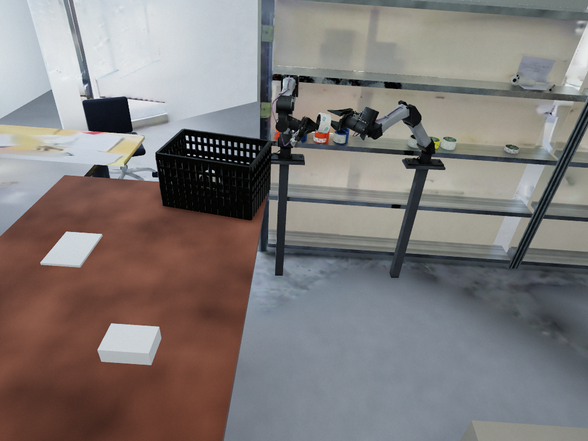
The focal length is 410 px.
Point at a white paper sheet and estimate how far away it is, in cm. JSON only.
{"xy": [537, 64], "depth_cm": 232.7}
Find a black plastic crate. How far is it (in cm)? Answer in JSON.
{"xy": [237, 185], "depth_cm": 177.3}
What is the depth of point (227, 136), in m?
1.97
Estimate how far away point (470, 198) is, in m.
2.82
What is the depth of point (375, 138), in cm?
197.4
